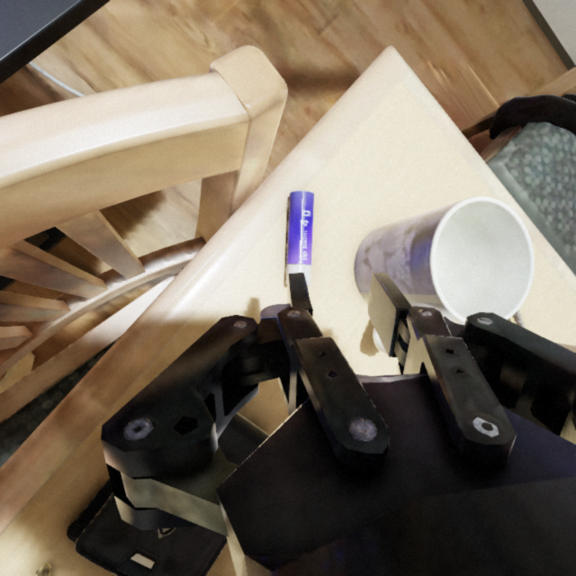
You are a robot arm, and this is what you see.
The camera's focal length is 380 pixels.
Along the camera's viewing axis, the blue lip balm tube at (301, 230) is 27 centimetres out.
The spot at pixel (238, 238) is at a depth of 27 centimetres.
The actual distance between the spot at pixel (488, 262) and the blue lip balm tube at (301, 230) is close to 13 centimetres.
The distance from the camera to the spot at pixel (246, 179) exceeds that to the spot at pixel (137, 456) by 17 centimetres.
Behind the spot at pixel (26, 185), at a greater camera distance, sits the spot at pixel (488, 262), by 11 centimetres.
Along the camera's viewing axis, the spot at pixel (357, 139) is 30 centimetres out.
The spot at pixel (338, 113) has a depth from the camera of 30 centimetres.
